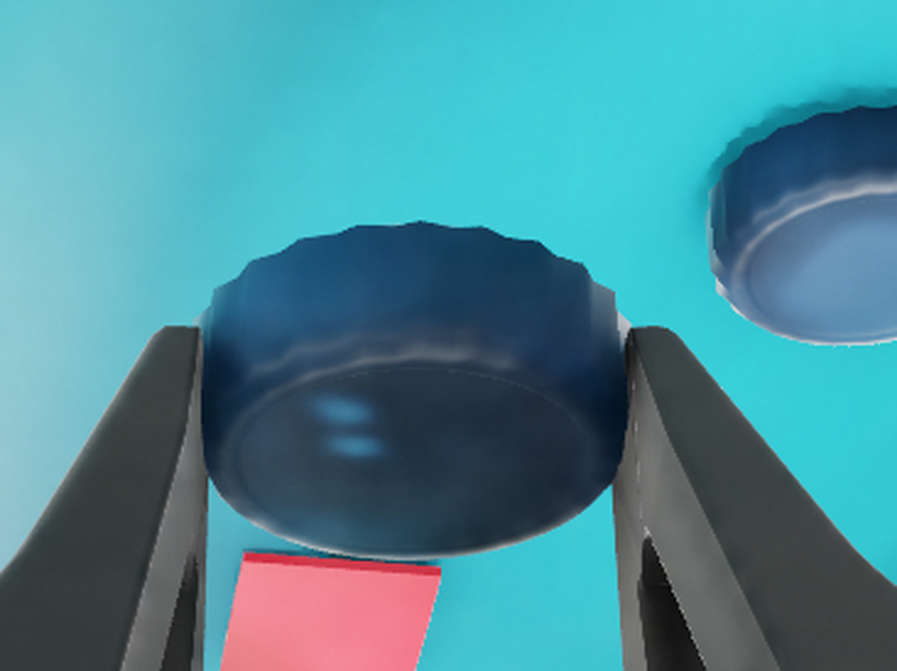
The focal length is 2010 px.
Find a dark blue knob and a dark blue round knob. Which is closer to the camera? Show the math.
Dark blue knob: pixel (829, 241), depth ≈ 21.0 cm
Dark blue round knob: pixel (324, 351), depth ≈ 13.3 cm
Depths: 13.3 < 21.0
Closer: dark blue round knob
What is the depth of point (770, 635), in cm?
10.2
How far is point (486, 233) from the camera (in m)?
0.136
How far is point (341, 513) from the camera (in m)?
0.150
